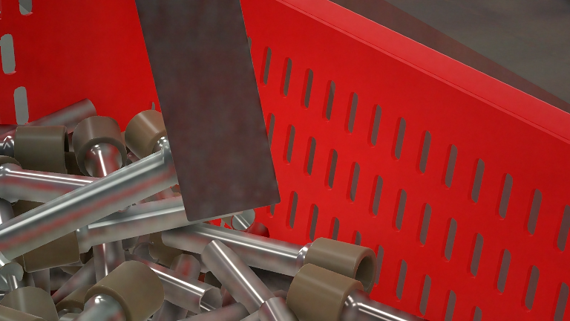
<question>What's farther from the viewpoint: the silver tube @ x=121, y=188 or the red plastic basket @ x=363, y=69?
Options: the red plastic basket | the silver tube</question>
<answer>the red plastic basket</answer>
<question>Does the camera see point x=303, y=239 from a shorter distance than point x=228, y=166?
Options: Yes | No</question>
<answer>No</answer>
<question>Is distance camera to point x=32, y=76 smaller than 1000 mm?
Options: Yes | No</question>
<answer>Yes</answer>
<question>Depth reading at point x=207, y=167?
Options: 682 mm | 484 mm</question>
<answer>484 mm</answer>
<question>What's the z-distance of point x=397, y=169 from the camera?
Options: 363 mm | 588 mm</question>
<answer>588 mm</answer>
<question>depth from camera for point x=428, y=58
Options: 582 mm | 912 mm | 1429 mm | 372 mm</question>
<answer>582 mm</answer>
<question>Along the viewing direction, how far away is point x=250, y=232?
Options: 1024 mm | 405 mm | 644 mm</question>
<answer>644 mm</answer>
<question>I need the actual distance from the red plastic basket @ x=363, y=69 to the silver tube @ x=121, y=188, not the on-screen one.
Options: 646 mm | 297 mm | 136 mm | 63 mm</question>
<answer>136 mm</answer>
